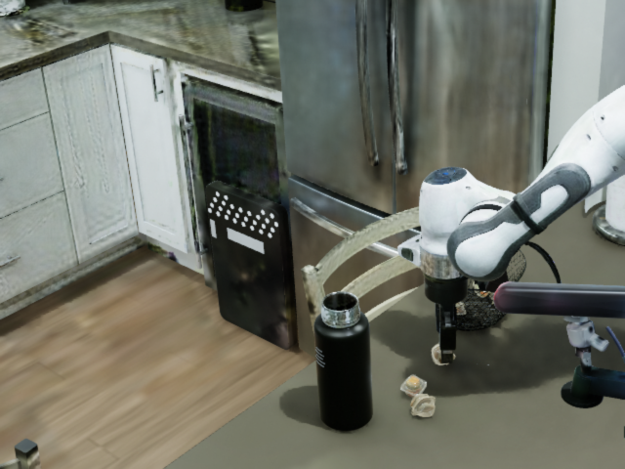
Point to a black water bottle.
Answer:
[350,345]

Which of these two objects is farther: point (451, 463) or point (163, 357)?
point (163, 357)

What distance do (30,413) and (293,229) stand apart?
3.311 feet

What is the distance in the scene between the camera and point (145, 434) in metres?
3.250

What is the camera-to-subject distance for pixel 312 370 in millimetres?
1945

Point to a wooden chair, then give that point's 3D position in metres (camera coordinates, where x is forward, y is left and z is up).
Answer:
(315,285), at (2.179, -0.007, -0.104)

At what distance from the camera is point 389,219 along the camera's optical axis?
7.862 ft

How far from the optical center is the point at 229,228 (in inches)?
138.93

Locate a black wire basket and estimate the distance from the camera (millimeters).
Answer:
[495, 321], 2040 millimeters

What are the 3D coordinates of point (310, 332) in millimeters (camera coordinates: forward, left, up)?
(3409, 8, -310)

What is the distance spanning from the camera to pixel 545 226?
161.1 cm

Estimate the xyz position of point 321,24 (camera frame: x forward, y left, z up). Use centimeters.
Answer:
(283.9, -2.4, 55.2)

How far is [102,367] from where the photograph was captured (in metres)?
3.565

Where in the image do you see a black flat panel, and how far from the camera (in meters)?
(255, 308), 3.610 meters

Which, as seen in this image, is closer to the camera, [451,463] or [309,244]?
[451,463]

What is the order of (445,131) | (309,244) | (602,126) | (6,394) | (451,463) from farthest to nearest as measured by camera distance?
(6,394)
(309,244)
(445,131)
(451,463)
(602,126)

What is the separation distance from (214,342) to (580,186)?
88.63 inches

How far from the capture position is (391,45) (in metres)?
2.603

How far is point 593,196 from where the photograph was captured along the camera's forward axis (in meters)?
2.380

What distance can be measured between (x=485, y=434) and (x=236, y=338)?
1.982 m

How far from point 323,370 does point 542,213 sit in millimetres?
433

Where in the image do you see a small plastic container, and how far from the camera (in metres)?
[418,405], 1.795 metres

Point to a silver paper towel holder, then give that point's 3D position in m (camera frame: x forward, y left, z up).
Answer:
[599, 222], at (2.310, -0.614, 0.026)
